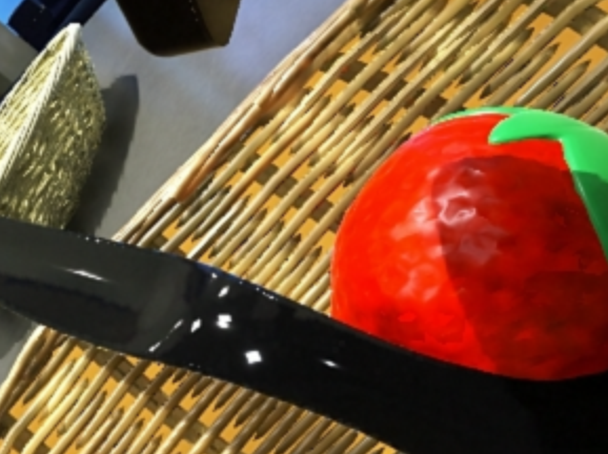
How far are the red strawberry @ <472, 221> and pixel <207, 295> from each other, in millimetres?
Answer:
33 mm
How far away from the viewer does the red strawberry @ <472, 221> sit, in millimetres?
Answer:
72 mm
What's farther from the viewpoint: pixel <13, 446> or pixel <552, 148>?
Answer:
pixel <13, 446>
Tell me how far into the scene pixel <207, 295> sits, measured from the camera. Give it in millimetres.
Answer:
78 mm
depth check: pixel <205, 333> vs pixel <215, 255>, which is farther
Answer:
pixel <215, 255>
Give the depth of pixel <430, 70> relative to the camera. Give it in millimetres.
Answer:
111 mm
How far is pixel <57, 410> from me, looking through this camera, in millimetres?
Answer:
105 mm
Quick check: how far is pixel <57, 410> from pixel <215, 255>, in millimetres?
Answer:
42 mm
